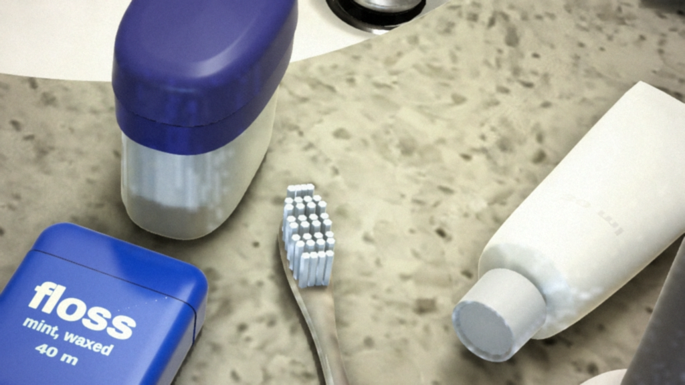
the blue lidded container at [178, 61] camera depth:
367 millimeters
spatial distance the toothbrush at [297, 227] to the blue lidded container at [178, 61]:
51 millimeters
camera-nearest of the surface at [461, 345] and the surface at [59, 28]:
The surface at [461, 345]
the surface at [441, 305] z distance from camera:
403 millimeters
